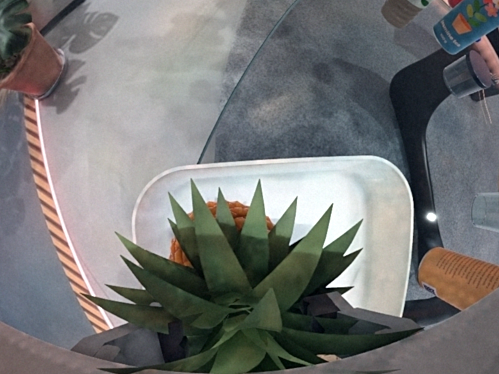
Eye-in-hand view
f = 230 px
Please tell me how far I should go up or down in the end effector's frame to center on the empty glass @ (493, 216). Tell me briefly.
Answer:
Move the gripper 10 mm up.
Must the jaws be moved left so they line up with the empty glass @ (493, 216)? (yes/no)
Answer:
no
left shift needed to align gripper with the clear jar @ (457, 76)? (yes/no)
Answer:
no
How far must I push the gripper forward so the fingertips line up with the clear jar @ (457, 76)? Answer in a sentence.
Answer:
The approach-axis offset between the TCP and the clear jar @ (457, 76) is 132 mm.
